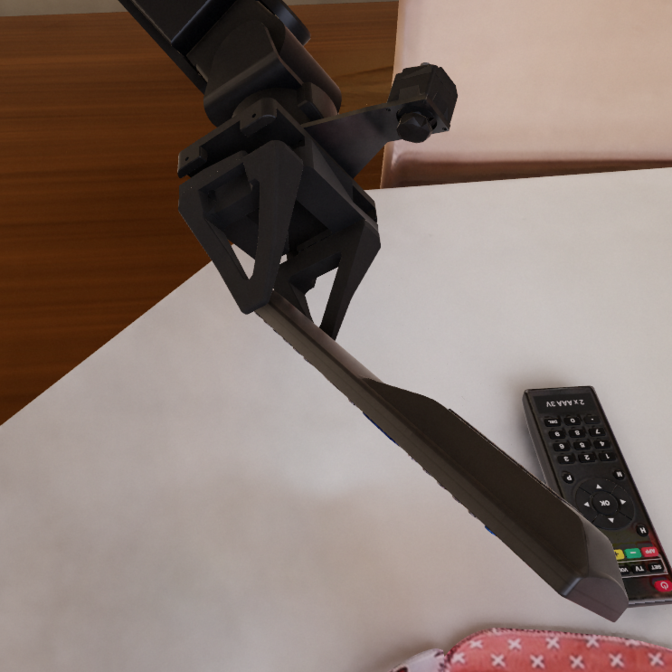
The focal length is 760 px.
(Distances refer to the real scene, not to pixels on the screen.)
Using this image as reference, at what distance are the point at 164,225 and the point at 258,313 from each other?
5.042 ft

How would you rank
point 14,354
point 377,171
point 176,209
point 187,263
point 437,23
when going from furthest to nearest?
point 377,171, point 176,209, point 187,263, point 14,354, point 437,23

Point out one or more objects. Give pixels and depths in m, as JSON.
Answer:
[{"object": "long black remote", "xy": [460, 469], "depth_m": 0.254}]

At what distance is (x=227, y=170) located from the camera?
372 millimetres

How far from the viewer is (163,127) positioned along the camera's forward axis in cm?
210.3

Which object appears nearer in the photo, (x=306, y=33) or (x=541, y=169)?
(x=306, y=33)

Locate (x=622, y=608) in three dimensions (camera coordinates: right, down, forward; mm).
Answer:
(93, 88, 246)

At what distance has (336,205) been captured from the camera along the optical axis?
404 mm

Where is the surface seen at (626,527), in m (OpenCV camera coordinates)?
(0.161, 0.106, 0.421)

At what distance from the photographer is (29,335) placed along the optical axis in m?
1.56

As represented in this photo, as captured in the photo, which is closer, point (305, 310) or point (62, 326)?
point (305, 310)

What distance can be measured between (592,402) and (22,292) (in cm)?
144.3

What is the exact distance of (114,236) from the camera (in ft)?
5.85

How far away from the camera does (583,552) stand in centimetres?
22.5

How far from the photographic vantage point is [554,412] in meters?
0.47

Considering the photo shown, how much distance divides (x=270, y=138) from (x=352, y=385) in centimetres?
15.8

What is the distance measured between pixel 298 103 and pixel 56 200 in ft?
5.27

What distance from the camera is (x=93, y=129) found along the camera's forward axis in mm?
2083
